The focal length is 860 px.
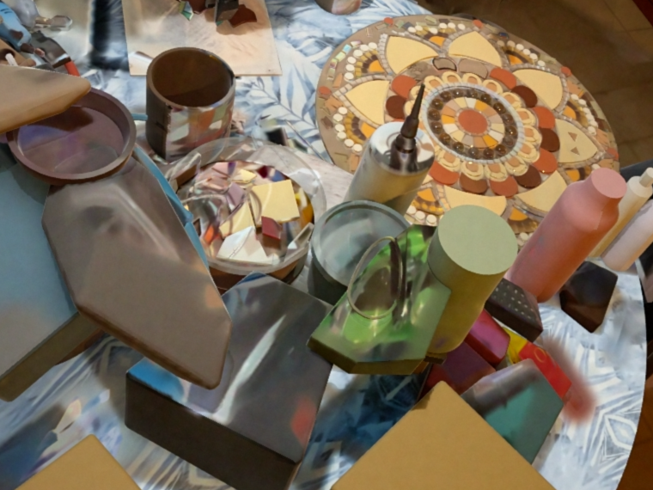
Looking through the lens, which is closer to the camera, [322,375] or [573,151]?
[322,375]

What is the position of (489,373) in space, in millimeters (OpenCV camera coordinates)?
(201, 158, 1063)

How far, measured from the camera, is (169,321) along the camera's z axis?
790 mm

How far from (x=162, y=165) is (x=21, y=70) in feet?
0.640

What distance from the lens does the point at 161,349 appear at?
2.568 ft

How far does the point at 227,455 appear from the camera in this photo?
872mm

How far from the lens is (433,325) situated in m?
0.884

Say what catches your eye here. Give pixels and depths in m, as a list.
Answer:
- green box (375,319): 0.869 m
- beige slab (7,94): 0.812 m
- pink cylindrical container (564,241): 1.052 m
- dark angular block (586,282): 1.178 m
- green cylinder (468,250): 0.891 m

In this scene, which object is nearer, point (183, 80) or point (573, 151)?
point (183, 80)

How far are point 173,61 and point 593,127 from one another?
2.212ft

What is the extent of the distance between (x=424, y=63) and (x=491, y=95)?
119 mm

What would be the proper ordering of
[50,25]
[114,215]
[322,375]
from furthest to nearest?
[50,25] > [322,375] > [114,215]

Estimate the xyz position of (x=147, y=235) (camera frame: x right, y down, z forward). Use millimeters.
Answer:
(-166, -9, 808)

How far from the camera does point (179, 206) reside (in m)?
0.879

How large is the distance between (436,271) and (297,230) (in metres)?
0.180

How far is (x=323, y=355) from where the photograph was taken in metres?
0.874

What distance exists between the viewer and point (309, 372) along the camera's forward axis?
2.848 feet

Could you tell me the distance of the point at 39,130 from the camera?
0.855 m
